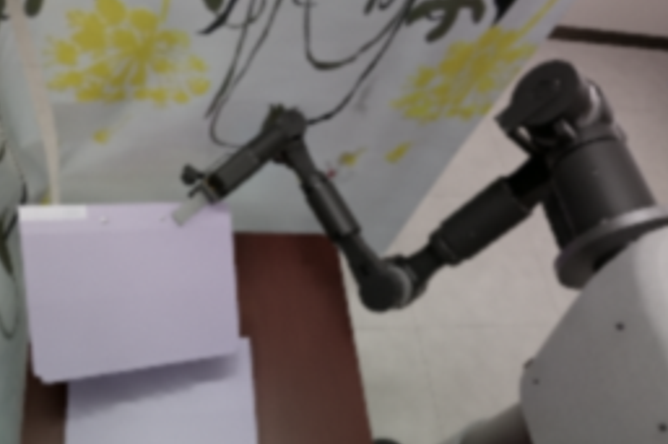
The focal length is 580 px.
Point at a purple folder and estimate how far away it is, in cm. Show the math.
Location: (141, 273)
Edges: (26, 294), (236, 279)
Span in the image = sqrt((236 - 26)^2 + (294 - 279)^2) = 211 px
True span ≈ 31.9 cm
Depth = focal length * true span / span in the image = 580 * 31.9 / 211 = 87.7 cm
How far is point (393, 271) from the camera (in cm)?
103.7
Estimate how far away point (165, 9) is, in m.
0.82
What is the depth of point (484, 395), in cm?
200.2
